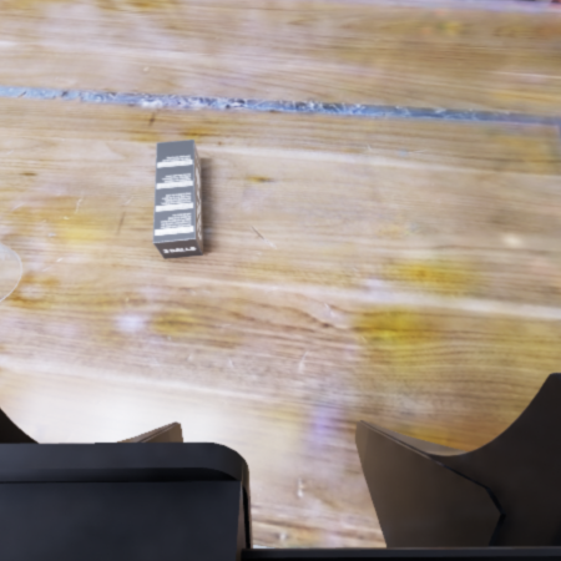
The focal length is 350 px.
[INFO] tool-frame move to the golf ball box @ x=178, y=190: left 9.5 centimetres, up 3.9 centimetres and forward 26.4 centimetres
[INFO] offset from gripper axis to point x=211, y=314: left 5.8 centimetres and down 7.6 centimetres
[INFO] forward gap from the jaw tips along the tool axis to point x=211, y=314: 19.9 centimetres
